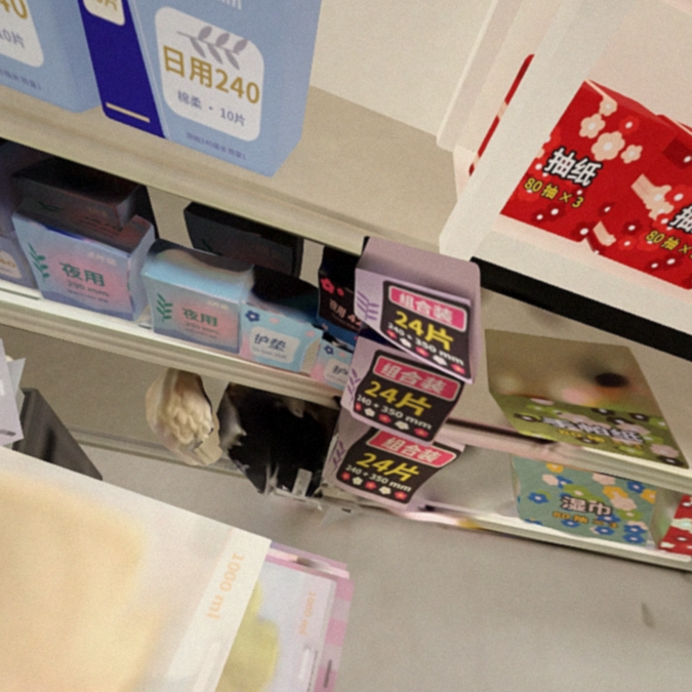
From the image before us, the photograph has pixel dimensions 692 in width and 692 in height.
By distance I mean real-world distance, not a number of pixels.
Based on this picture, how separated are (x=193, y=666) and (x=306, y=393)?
0.358 meters

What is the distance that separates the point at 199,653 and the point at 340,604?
31.6 centimetres

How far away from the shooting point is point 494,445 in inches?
22.84

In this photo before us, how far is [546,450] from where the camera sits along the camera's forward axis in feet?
1.903

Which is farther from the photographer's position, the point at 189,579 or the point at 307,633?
the point at 307,633

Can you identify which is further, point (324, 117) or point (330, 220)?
point (324, 117)

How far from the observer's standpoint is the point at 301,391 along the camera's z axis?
571mm

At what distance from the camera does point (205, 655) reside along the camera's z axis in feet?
0.867

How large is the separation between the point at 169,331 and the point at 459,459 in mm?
832

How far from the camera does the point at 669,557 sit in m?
1.014

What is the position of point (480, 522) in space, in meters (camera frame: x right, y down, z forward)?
(0.358, 0.468, 0.900)

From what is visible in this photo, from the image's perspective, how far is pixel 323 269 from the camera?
17.80 inches

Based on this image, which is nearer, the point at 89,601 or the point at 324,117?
the point at 89,601

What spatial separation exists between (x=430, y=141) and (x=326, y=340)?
38.5 centimetres

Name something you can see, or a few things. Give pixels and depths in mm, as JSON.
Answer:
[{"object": "small pad pack", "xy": [278, 306], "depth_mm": 492}]

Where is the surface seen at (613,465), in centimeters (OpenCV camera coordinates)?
(48.3, 21.6, 60.4)

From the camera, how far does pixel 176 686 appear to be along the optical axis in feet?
0.819

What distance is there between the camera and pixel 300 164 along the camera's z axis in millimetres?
421
